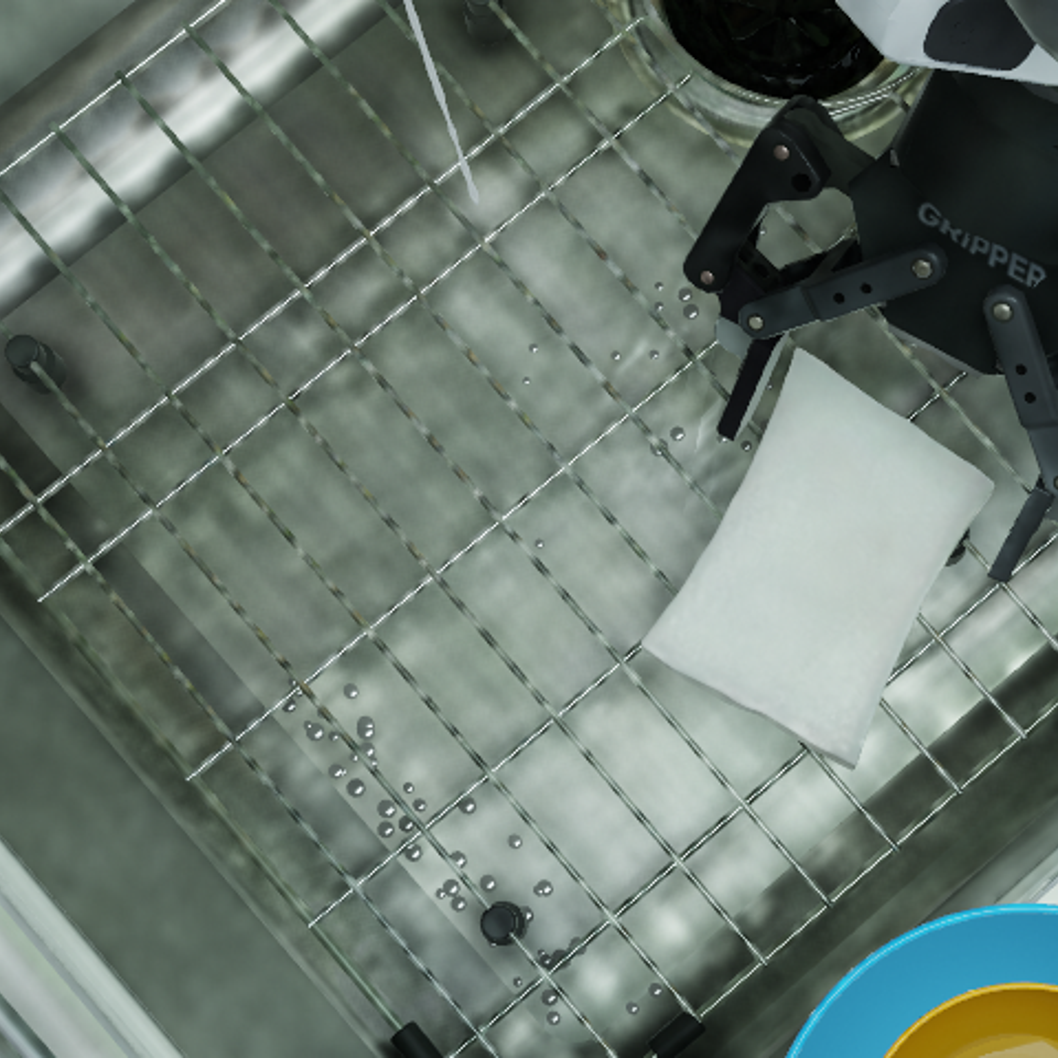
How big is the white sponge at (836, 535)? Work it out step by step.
True size ≈ 10.4 cm
Opposite edges: (745, 710), (899, 416)
Size in the image = √((899 - 745)² + (710 - 416)²) = 332 px
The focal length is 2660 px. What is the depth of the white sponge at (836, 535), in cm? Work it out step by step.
Distance from the camera = focal length × true size / size in the image = 2660 × 10.4 / 332 = 83.3 cm
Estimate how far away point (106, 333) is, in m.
0.882
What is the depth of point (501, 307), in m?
0.890
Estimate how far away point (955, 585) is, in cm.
87.6
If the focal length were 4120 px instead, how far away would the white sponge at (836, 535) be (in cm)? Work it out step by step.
Distance from the camera = focal length × true size / size in the image = 4120 × 10.4 / 332 = 129.1 cm
